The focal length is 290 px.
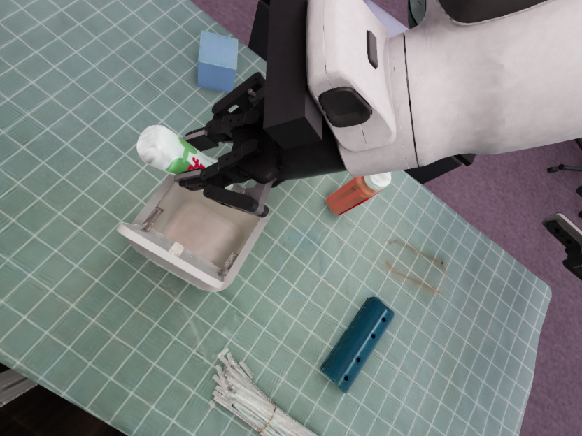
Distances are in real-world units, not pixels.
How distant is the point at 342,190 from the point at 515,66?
402mm

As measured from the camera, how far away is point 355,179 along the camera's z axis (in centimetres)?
50.8

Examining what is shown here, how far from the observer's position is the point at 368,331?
1.784 feet

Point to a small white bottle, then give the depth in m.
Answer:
(159, 137), 0.255 m

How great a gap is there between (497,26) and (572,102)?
2.05 inches

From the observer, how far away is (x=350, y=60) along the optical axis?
146mm

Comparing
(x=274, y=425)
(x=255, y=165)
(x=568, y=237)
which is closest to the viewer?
(x=255, y=165)

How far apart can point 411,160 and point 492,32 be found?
73mm

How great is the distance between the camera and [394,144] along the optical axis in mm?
188

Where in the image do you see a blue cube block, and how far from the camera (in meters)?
[215, 56], 0.543 meters

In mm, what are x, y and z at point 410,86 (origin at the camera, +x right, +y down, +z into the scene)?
(67, -74, 170)

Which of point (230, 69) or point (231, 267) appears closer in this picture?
point (231, 267)

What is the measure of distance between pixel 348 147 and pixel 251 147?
0.280 feet

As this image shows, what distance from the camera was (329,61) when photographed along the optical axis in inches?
5.61

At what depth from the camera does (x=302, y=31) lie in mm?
167

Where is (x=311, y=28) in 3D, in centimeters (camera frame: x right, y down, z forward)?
(1.0, -9.5, 15.1)

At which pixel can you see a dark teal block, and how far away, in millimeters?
(364,321), 553 millimeters

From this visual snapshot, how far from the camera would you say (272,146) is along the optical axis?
242 mm

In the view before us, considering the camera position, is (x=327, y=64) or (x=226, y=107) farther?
(x=226, y=107)

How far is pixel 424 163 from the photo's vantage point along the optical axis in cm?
20.2
